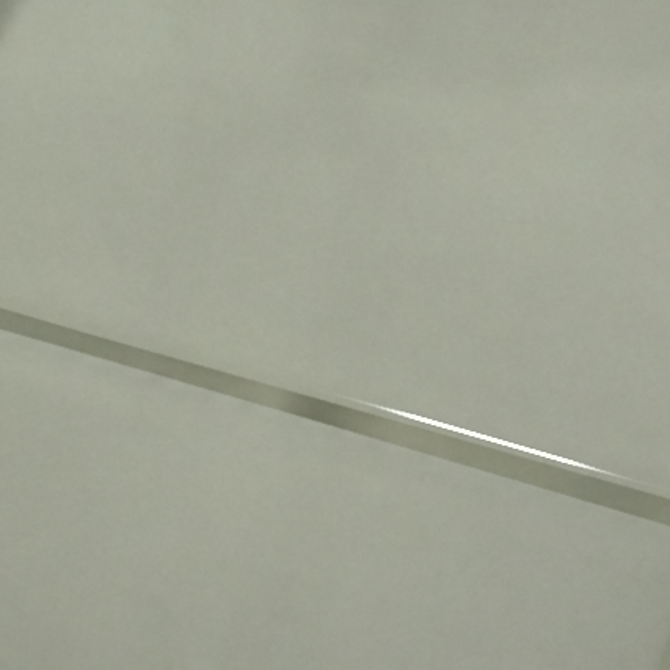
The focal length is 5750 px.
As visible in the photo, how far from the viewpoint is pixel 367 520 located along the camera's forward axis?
506 millimetres

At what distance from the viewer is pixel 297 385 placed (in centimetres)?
51.5

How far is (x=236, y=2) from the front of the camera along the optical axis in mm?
539

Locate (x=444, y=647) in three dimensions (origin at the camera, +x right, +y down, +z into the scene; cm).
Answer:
(1.0, 2.7, 49.9)

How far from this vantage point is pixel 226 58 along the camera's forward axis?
53.5 centimetres

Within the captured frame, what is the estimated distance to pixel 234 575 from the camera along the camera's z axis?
503mm

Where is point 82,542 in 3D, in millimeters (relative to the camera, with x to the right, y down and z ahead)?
(-22, 18, 505)

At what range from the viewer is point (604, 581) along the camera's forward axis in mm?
503

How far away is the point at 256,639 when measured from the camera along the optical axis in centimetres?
49.9

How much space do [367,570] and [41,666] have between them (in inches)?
1.18

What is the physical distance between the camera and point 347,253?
52.2 cm

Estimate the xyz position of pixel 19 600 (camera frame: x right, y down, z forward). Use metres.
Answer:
(-0.027, 0.023, 0.501)

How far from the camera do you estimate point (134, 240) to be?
523 millimetres
